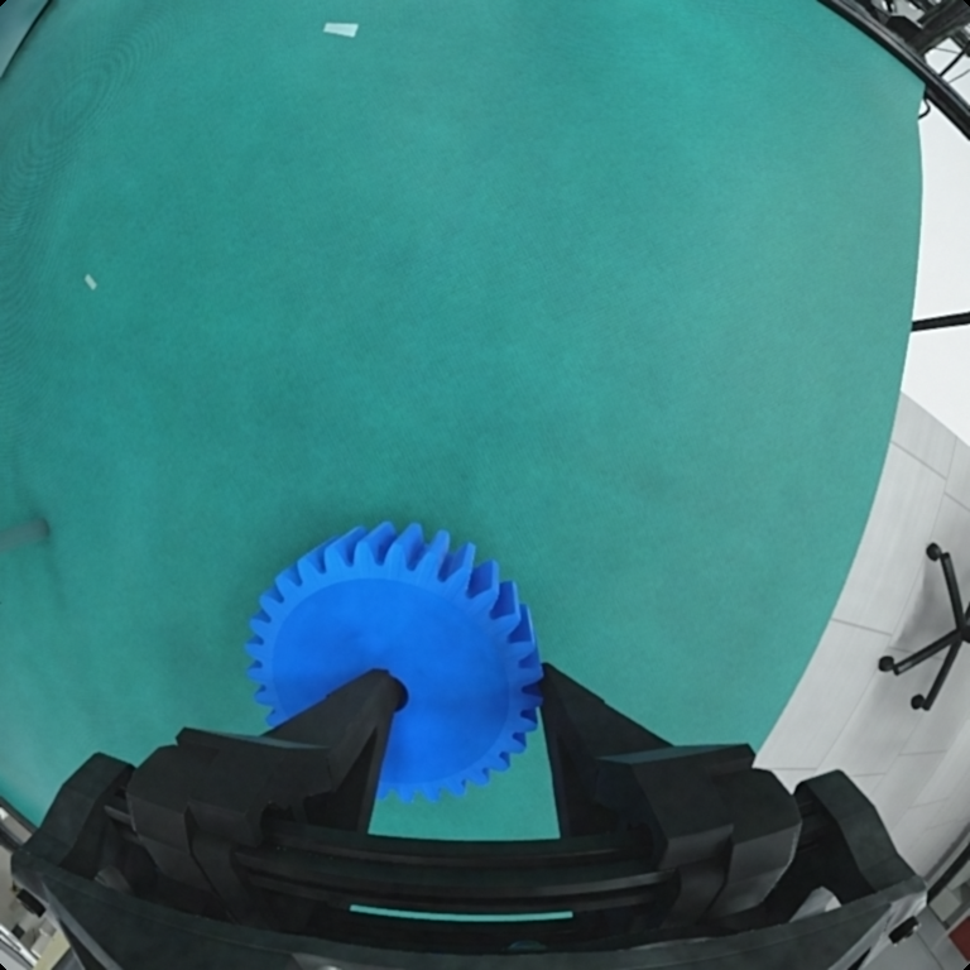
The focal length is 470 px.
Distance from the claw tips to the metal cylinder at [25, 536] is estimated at 10 inches.
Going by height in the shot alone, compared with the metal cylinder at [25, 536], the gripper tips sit lower.
